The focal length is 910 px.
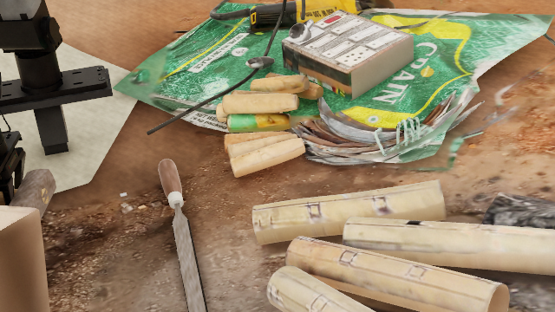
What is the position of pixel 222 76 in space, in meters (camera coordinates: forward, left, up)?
(1.665, 0.101, 0.145)

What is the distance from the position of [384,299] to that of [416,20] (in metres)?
0.80

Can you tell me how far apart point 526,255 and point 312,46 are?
66.5 centimetres

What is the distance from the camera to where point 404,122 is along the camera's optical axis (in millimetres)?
1381

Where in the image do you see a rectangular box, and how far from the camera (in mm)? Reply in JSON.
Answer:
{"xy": [370, 54], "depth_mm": 1523}

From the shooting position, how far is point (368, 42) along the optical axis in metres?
1.56

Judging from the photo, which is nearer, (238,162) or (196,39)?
(238,162)

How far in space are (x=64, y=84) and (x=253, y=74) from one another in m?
0.35

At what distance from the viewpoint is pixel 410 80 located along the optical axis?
153.0 centimetres

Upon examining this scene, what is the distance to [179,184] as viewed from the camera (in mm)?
1353

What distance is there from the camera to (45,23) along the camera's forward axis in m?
1.34

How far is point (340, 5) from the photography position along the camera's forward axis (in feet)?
5.86

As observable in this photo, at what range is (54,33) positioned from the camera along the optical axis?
136.1 cm

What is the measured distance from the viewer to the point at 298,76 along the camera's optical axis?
150.2 cm

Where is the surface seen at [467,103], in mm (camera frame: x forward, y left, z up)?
(1417, -297, 82)

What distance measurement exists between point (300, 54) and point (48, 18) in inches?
17.70

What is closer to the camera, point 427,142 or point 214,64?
point 427,142

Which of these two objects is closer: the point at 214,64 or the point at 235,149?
the point at 235,149
